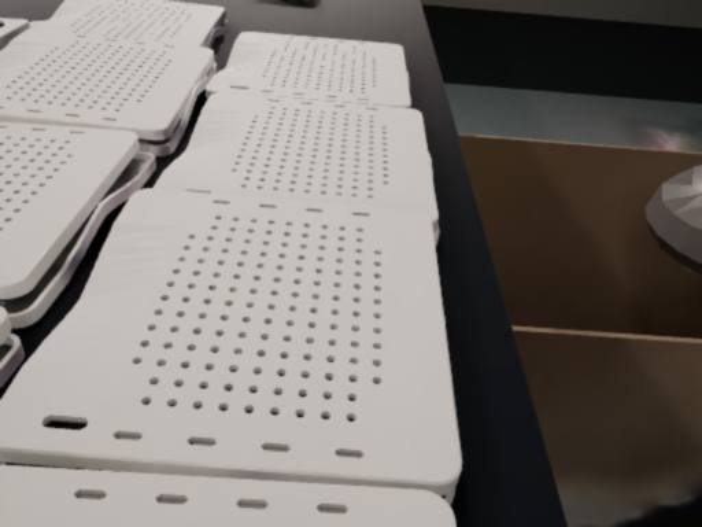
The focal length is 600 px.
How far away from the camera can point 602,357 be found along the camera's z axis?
1.532ft

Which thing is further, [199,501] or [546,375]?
[546,375]

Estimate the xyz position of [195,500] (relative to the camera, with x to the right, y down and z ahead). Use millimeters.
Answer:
(-30, 46, 116)

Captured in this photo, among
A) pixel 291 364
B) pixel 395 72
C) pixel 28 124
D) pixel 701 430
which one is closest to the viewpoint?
pixel 291 364

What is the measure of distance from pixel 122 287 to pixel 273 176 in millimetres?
77

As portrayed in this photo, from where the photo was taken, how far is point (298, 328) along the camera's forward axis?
0.15 meters

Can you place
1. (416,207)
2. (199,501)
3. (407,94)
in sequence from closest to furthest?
(199,501) < (416,207) < (407,94)

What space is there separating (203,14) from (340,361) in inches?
12.75

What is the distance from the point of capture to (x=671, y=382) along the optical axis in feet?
1.58

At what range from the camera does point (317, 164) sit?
0.23m

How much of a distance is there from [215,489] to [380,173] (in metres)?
0.14

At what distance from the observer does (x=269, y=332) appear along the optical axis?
0.501ft

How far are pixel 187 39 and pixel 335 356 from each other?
26.9cm

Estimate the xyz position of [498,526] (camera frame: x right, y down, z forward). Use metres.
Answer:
(0.032, 0.057, 0.130)

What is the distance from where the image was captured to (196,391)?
0.14 meters

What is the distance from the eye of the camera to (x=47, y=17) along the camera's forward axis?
40.7 centimetres

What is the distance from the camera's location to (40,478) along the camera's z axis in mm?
117

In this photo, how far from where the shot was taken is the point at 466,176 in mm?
263

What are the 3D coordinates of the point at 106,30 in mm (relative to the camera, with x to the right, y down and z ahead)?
(-142, -135, 345)

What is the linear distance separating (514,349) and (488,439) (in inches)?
1.41

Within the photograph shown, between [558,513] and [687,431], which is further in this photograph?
[687,431]

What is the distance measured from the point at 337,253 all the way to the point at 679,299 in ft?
2.82

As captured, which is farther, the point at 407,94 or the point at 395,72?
the point at 395,72
